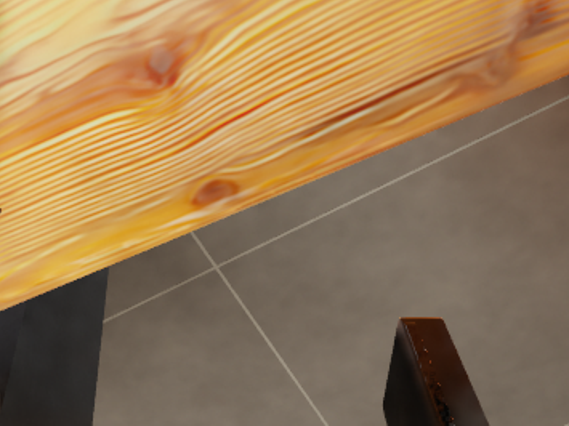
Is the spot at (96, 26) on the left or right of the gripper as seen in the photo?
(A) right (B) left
(B)
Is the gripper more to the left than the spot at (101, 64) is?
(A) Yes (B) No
(B)
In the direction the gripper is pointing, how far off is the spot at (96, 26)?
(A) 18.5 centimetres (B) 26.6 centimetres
(A)
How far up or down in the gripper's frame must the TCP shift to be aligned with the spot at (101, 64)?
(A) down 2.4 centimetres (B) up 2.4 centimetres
(A)
